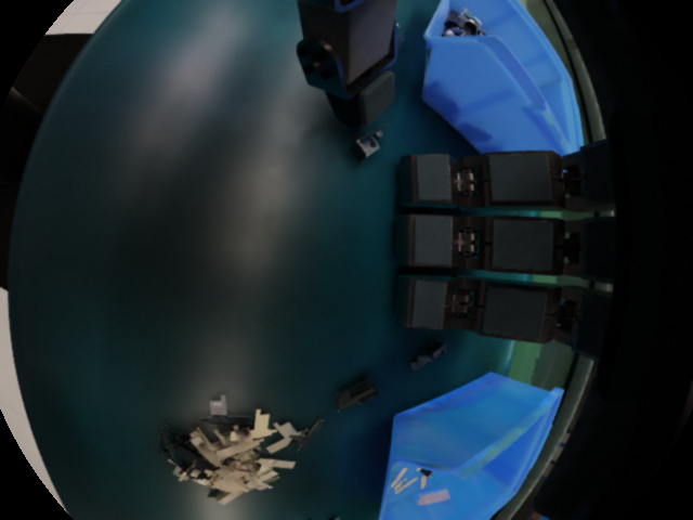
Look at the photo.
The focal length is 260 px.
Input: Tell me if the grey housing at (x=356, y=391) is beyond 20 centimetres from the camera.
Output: No.
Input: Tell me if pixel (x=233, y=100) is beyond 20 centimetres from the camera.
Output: No.
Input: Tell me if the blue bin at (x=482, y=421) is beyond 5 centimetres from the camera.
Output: Yes.
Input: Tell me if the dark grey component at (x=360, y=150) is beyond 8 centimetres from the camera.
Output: Yes.
